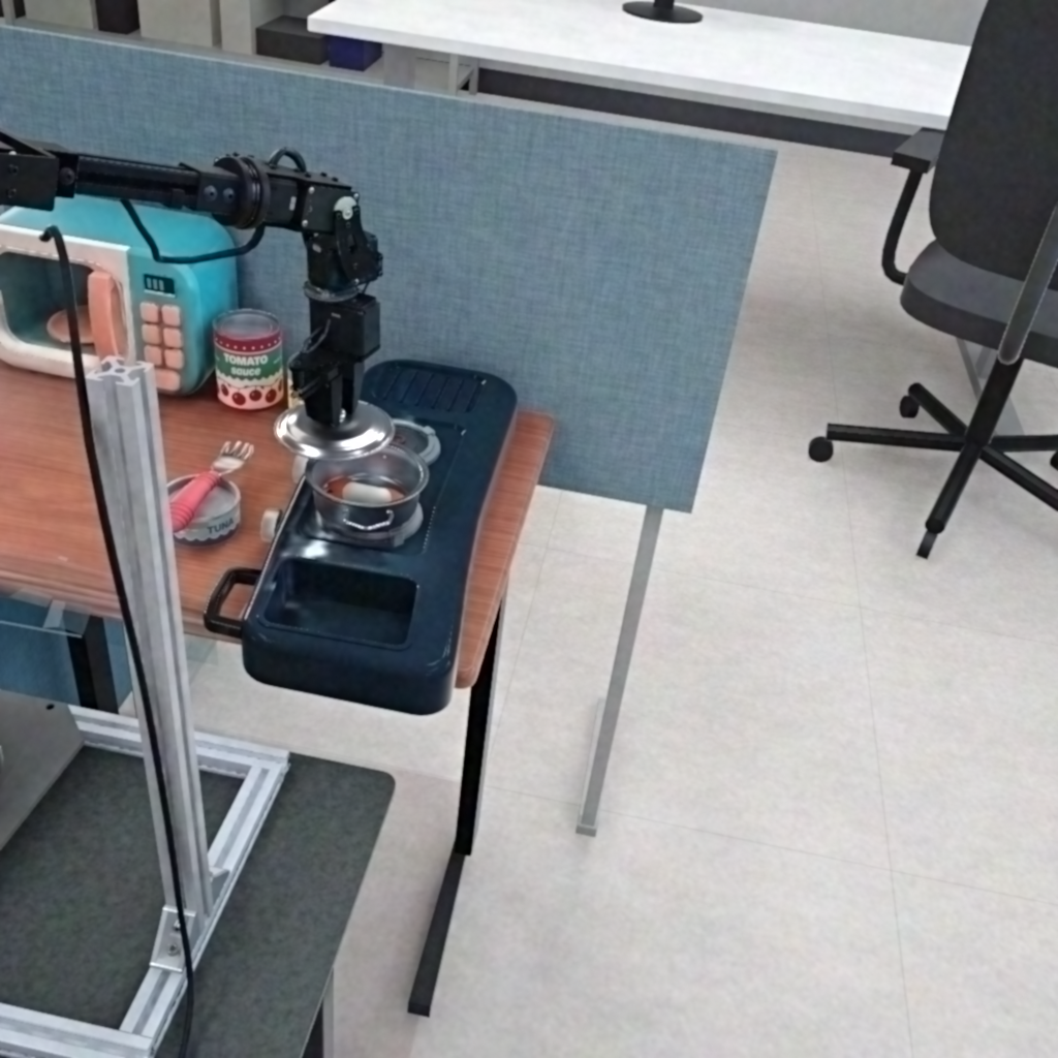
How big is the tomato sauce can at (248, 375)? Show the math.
Real span: about 10.4 cm
Opposite edges: (246, 309), (250, 412)
Apparent span = sqrt((250 - 246)^2 + (412 - 309)^2) = 103 px
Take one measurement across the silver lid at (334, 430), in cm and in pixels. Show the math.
Real span: about 9.4 cm
Opposite edges: (273, 432), (394, 430)
Apparent span = sqrt((394 - 273)^2 + (432 - 430)^2) = 121 px
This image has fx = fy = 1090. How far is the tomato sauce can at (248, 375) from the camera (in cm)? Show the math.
Depth = focal length * real span / apparent span = 1090 * 10.4 / 103 = 110.1 cm
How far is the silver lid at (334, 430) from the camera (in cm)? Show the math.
Depth = focal length * real span / apparent span = 1090 * 9.4 / 121 = 84.7 cm
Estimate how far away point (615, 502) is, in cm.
223.6
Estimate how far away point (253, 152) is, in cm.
105.0
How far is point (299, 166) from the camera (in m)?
0.737
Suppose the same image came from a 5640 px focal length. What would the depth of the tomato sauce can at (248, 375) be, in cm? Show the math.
Depth = focal length * real span / apparent span = 5640 * 10.4 / 103 = 569.5 cm
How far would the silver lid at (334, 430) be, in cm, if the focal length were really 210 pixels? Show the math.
Depth = focal length * real span / apparent span = 210 * 9.4 / 121 = 16.3 cm
